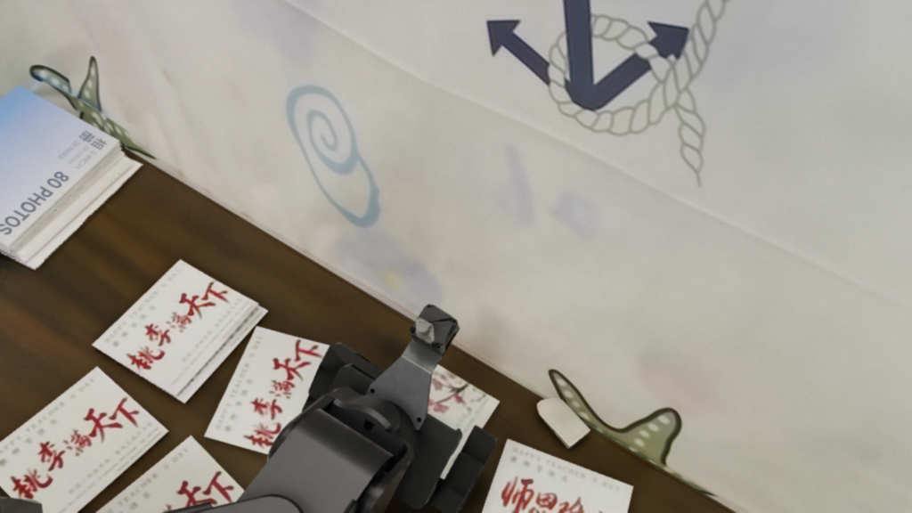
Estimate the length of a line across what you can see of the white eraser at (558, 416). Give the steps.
Real size ≈ 4.6 cm
Opposite edges: (543, 399), (579, 439)
Size in pixels = √((579 − 543)² + (439 − 399)²) = 54 px
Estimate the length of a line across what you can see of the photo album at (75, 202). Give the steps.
Real size ≈ 14.8 cm
Opposite edges: (12, 255), (129, 159)
Size in pixels = √((129 − 12)² + (255 − 159)²) = 151 px
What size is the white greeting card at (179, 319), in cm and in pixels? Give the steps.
Real size ≈ 10.9 cm
Opposite edges: (133, 371), (215, 280)
Size in pixels = √((215 − 133)² + (371 − 280)²) = 122 px
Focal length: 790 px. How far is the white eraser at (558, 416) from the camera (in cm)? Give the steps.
Distance = focal length × real size ÷ size in pixels = 790 × 4.6 ÷ 54 = 67.3 cm
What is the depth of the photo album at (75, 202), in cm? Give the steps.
Distance = focal length × real size ÷ size in pixels = 790 × 14.8 ÷ 151 = 77.4 cm
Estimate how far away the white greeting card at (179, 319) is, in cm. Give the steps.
Distance = focal length × real size ÷ size in pixels = 790 × 10.9 ÷ 122 = 70.6 cm
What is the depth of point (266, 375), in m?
0.682
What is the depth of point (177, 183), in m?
0.804
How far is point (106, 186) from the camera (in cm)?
78.6
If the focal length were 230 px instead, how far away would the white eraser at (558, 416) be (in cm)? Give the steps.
Distance = focal length × real size ÷ size in pixels = 230 × 4.6 ÷ 54 = 19.6 cm
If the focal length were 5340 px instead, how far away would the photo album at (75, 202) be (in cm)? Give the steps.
Distance = focal length × real size ÷ size in pixels = 5340 × 14.8 ÷ 151 = 523.4 cm
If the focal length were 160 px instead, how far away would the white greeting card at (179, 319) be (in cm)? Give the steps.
Distance = focal length × real size ÷ size in pixels = 160 × 10.9 ÷ 122 = 14.3 cm
